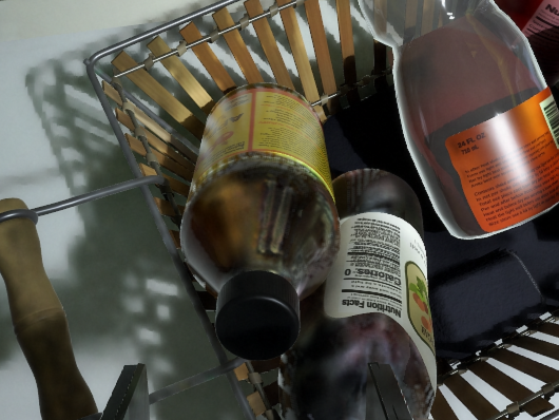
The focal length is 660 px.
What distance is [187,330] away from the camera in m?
0.383

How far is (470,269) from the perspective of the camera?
0.370m

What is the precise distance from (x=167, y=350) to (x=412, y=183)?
0.581 ft

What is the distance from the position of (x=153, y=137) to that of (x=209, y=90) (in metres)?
0.110

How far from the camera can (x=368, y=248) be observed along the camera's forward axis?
1.003ft

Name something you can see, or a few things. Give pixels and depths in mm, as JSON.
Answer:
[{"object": "clear bottle", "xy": [455, 52], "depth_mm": 336}]

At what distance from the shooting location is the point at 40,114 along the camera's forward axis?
439 mm

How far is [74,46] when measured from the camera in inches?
18.14

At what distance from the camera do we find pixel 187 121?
1.264ft

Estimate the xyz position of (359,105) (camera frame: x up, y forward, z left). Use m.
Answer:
(0.067, 0.426, -0.051)

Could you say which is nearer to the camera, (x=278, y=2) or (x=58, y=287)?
(x=278, y=2)

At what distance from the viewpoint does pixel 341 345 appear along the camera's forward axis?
262mm

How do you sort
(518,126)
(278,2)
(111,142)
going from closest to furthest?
(518,126)
(278,2)
(111,142)

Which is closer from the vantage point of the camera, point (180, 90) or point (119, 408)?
point (119, 408)

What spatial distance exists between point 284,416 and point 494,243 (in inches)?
7.07

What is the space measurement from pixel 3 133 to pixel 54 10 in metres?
0.093

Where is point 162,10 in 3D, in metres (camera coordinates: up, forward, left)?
(0.140, 0.465, 0.082)

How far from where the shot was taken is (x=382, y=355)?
260 mm
